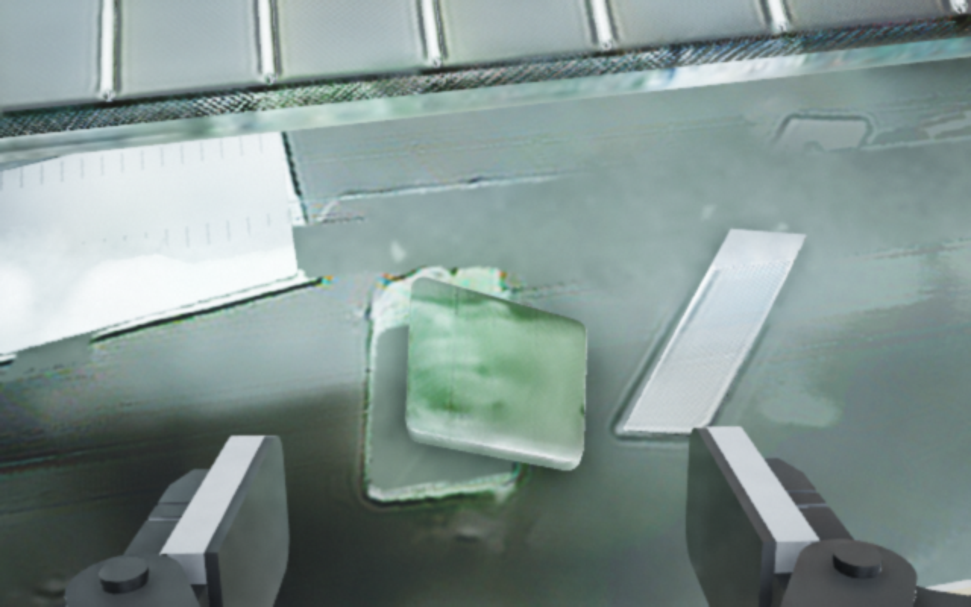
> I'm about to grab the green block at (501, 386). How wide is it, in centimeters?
roughly 4.0 centimeters
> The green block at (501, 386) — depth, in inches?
roughly 8.6 inches
